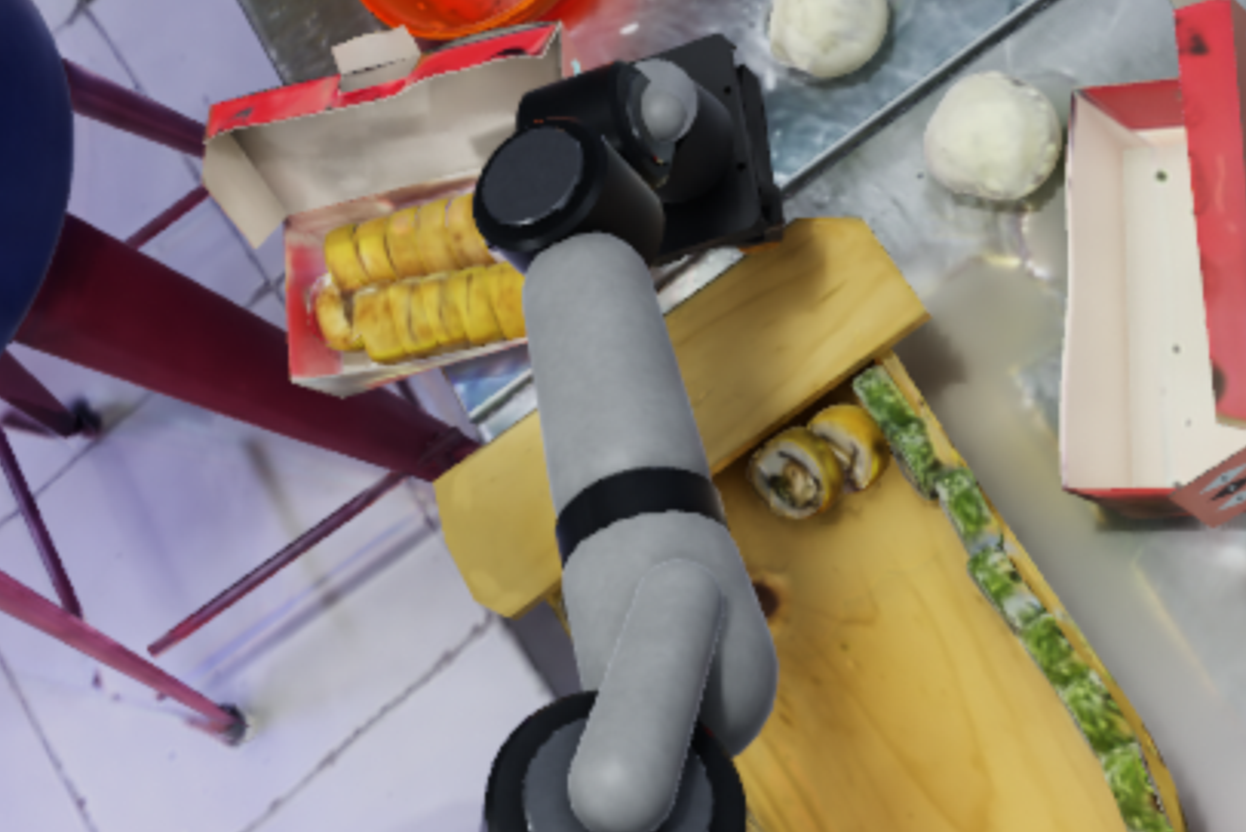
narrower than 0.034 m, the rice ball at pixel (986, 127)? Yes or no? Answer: no
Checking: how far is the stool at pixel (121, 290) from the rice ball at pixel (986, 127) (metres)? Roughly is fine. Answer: 0.8 m
